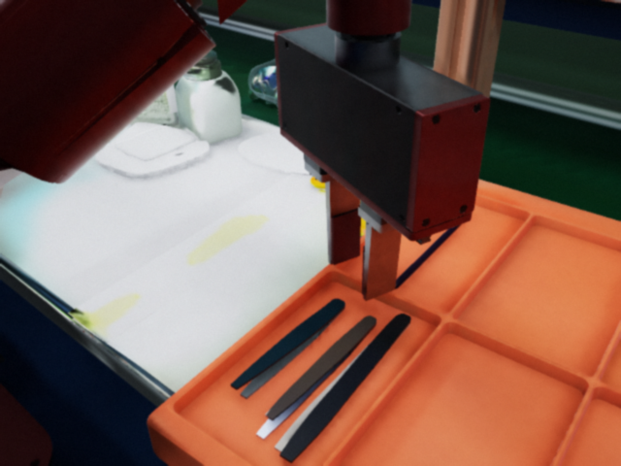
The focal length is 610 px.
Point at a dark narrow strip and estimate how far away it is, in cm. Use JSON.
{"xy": [278, 417], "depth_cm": 37.1}
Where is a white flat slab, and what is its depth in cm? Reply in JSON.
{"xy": [155, 149], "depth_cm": 70.5}
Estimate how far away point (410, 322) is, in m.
0.443
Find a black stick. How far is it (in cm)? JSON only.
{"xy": [416, 266], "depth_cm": 49.1}
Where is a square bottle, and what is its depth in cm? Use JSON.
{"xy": [212, 85], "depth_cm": 70.6}
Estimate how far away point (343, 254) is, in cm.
45.3
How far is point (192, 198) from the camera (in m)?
0.633
